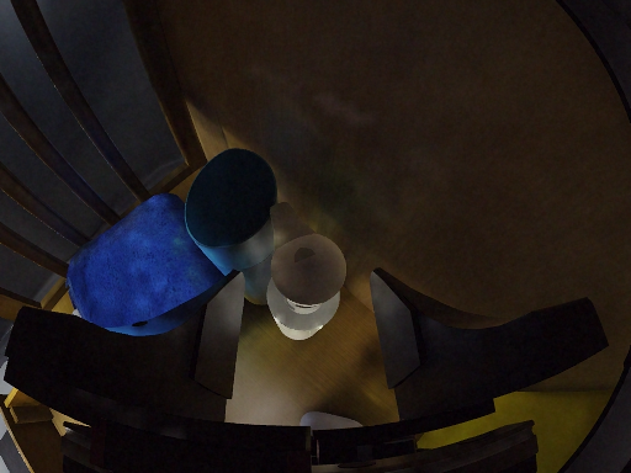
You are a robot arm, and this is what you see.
farther item, point x=323, y=166 vs point x=94, y=334	Point x=323, y=166
point x=240, y=341 distance from viewpoint	0.265m
sensor-to-point x=227, y=84 distance	0.171m
farther from viewpoint point x=58, y=293 vs point x=562, y=389	Point x=58, y=293
distance camera to point x=281, y=269	0.112m
3D distance between point x=281, y=269 and point x=240, y=341	0.192m
point-to-point distance point x=94, y=334–point x=323, y=166	0.148m
